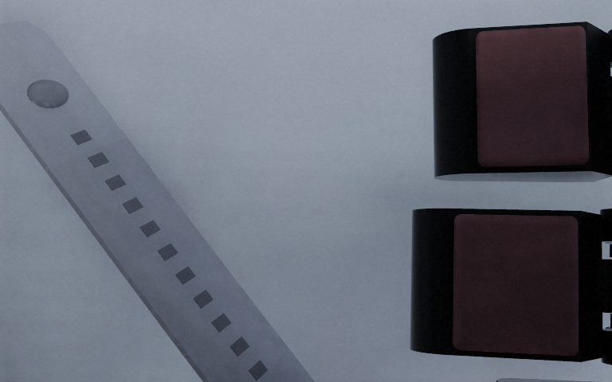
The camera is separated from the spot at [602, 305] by 5.1 inches.
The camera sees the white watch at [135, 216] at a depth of 4.9 inches.
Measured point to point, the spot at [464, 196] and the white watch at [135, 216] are 5.6 inches apart.
